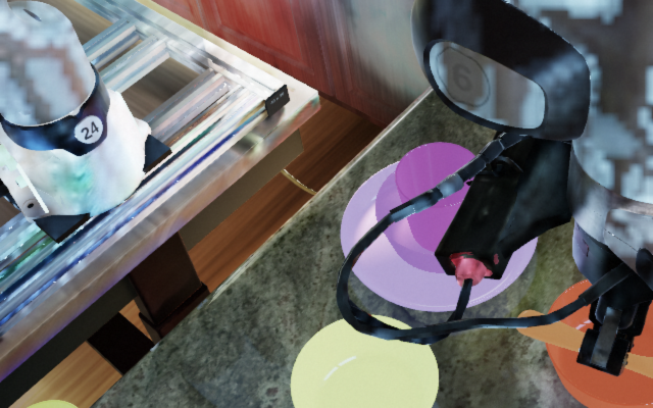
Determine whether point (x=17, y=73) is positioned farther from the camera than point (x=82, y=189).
No

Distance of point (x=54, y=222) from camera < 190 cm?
Yes

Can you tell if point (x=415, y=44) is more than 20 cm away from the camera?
Yes

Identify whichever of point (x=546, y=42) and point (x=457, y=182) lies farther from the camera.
point (x=457, y=182)

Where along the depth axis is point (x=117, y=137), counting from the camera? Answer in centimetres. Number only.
100.4

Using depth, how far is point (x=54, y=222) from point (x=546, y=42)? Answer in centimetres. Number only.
74.6

